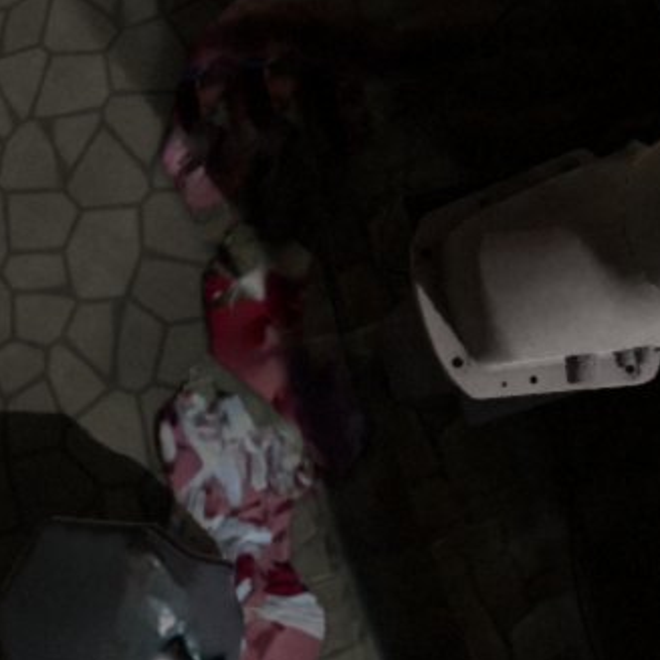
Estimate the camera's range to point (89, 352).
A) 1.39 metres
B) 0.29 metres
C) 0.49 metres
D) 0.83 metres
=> A
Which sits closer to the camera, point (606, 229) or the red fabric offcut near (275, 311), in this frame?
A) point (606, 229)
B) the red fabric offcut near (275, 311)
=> A
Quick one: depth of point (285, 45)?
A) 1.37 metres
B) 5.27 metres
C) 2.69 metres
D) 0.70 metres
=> A
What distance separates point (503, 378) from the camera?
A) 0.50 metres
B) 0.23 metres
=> A
